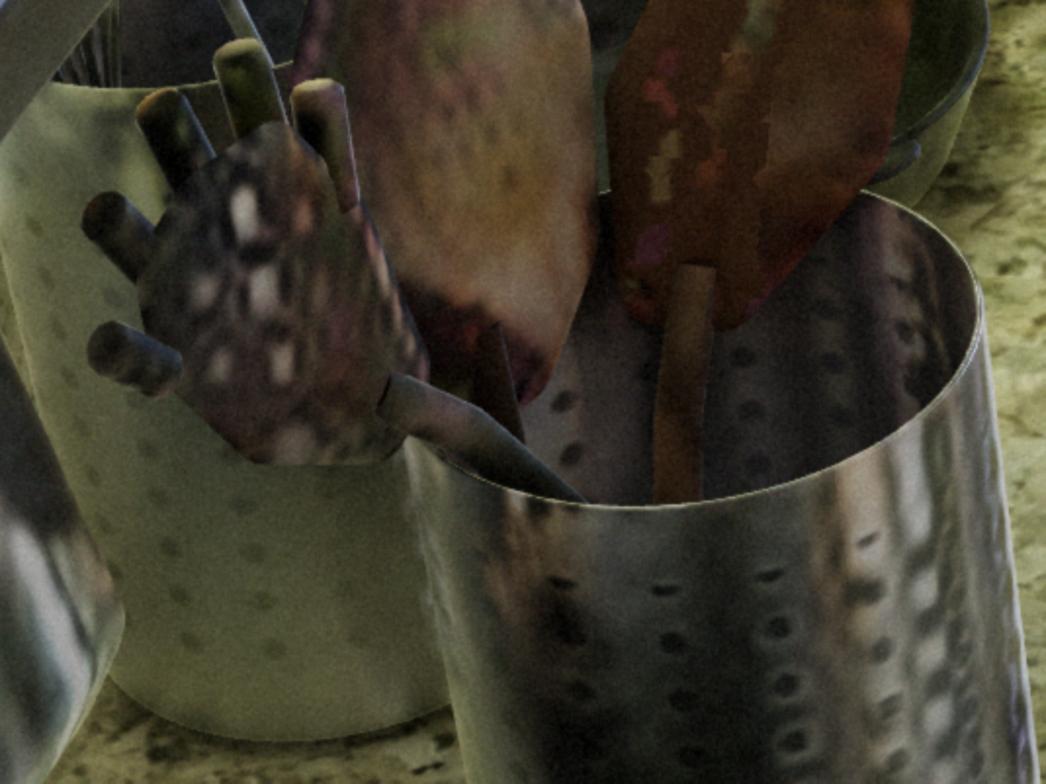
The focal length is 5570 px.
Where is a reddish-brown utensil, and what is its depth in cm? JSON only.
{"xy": [814, 40], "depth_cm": 110.4}
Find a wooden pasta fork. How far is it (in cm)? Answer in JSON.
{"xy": [227, 327], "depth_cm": 99.8}
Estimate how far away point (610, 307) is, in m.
1.135
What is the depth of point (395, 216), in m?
1.070
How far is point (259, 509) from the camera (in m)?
1.248
